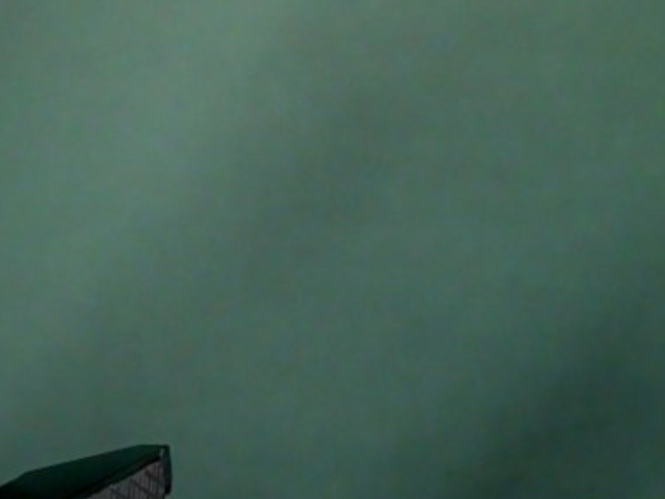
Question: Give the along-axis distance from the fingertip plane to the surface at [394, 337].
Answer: about 6.0 cm

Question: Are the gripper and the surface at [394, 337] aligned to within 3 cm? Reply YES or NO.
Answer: YES

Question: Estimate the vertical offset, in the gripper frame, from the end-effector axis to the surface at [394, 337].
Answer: 1.1 cm down

